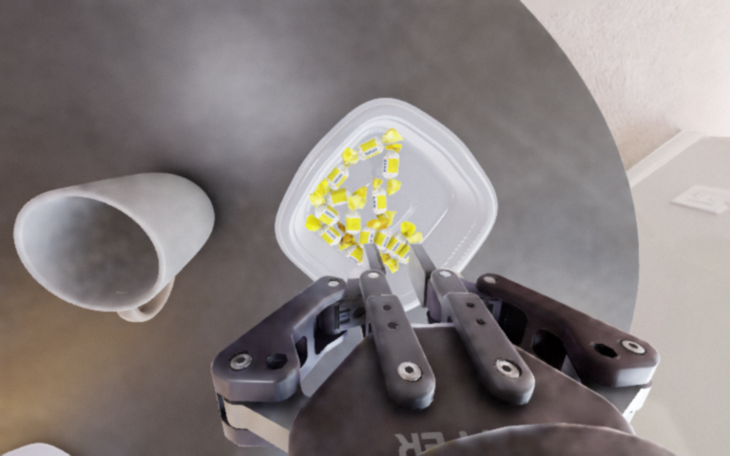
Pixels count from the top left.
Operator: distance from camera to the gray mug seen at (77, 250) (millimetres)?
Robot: 216
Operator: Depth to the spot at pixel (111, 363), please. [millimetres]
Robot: 347
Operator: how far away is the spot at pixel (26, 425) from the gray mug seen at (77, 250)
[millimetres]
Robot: 369
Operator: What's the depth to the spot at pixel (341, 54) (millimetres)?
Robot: 245
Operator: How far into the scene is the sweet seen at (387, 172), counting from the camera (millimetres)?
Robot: 270
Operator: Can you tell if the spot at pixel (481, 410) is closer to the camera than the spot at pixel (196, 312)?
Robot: yep
